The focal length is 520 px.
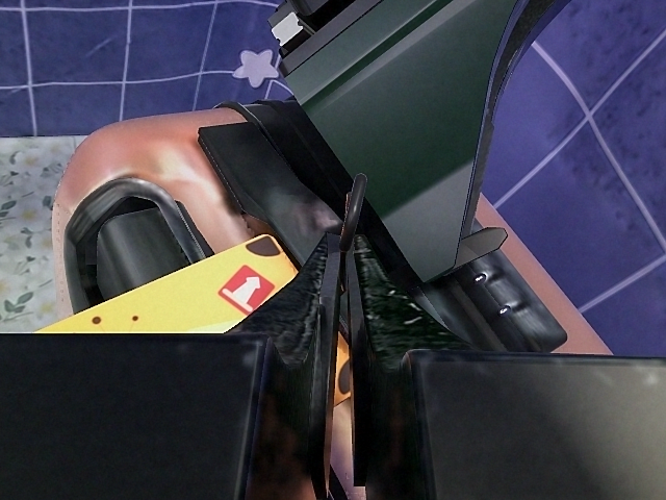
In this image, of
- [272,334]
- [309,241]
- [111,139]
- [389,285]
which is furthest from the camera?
[111,139]

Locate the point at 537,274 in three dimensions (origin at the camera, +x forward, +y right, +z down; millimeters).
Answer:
(258, 101, 12)

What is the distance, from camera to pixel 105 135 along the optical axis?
0.702 feet

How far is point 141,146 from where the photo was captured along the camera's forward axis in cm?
21.0

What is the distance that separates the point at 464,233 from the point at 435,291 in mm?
33

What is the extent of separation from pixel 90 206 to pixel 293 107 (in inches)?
4.43

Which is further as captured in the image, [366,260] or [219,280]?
[219,280]

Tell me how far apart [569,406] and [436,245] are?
0.14 metres

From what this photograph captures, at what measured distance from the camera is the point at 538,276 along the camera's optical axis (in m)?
0.26

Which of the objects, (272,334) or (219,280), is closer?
(272,334)

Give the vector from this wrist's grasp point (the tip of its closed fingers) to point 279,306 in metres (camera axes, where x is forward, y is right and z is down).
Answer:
(-0.049, -0.012, 0.016)

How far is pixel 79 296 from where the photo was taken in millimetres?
214

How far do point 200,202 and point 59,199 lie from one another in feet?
0.22

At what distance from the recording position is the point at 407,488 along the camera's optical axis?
40 mm

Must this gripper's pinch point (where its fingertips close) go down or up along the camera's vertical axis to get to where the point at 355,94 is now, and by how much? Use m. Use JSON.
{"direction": "up", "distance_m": 0.043}

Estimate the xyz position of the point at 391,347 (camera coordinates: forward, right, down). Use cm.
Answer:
(7.4, 0.8, 1.4)

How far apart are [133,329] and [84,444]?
138 millimetres

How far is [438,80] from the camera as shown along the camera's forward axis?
0.519 ft

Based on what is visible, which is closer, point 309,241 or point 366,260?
point 366,260

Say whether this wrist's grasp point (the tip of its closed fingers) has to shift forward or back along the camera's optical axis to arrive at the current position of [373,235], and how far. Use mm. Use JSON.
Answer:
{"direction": "forward", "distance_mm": 80}

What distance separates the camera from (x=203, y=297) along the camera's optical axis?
17.1 centimetres

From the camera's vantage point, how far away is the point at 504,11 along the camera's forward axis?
149mm

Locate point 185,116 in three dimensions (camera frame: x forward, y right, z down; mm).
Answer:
(235, -67, -60)

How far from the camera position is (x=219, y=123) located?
0.23 m

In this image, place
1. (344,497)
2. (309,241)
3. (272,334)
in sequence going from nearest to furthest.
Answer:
(272,334), (344,497), (309,241)

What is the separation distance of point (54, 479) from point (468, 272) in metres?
0.20

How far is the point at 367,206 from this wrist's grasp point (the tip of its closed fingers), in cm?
9.4
